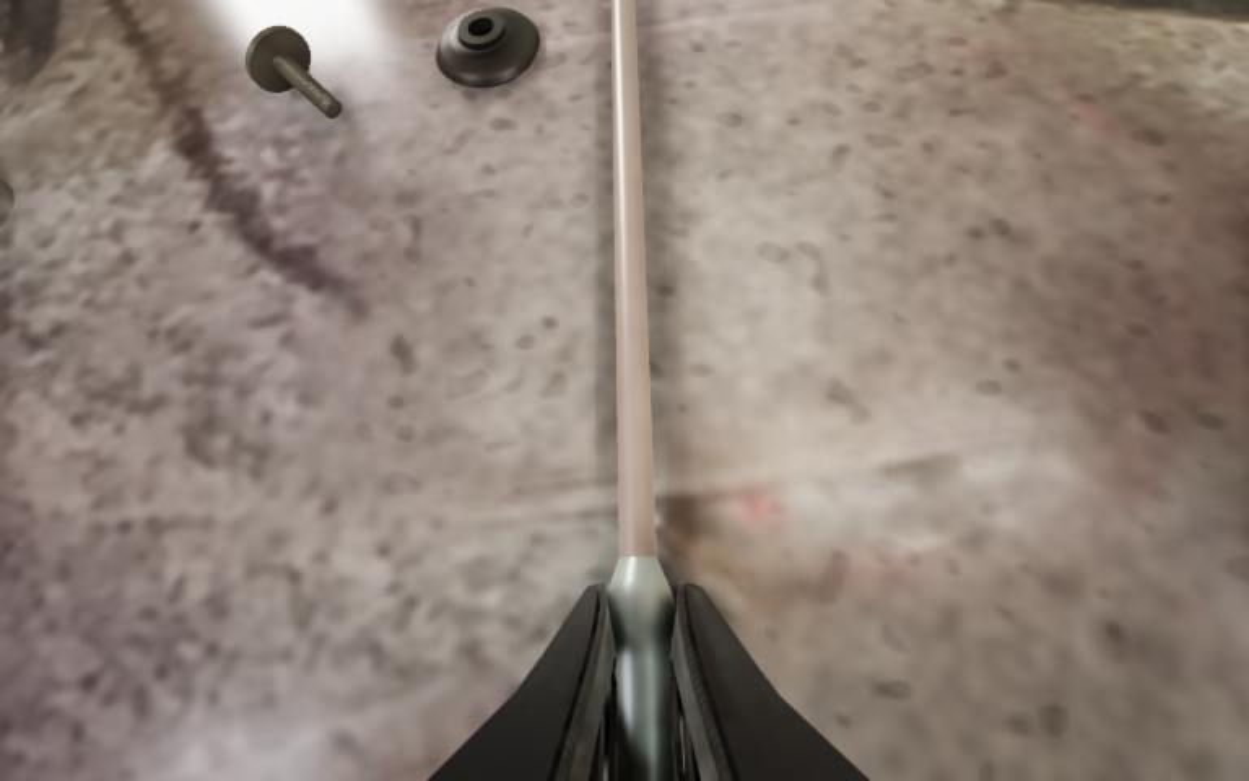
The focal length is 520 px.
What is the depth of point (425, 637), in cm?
10.5
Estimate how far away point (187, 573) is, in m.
0.113
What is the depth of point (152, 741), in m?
0.103
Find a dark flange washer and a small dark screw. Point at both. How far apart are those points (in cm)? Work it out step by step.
Dark flange washer: at (500, 57), depth ≈ 15.1 cm
Small dark screw: at (280, 59), depth ≈ 15.0 cm
Gap in the image plane ≈ 6.3 cm
Depth gap = 15.1 - 15.0 = 0.1 cm
Straight-line distance = √(gap in the image plane² + depth gap²) = √(6.3² + 0.1²) = 6.3 cm
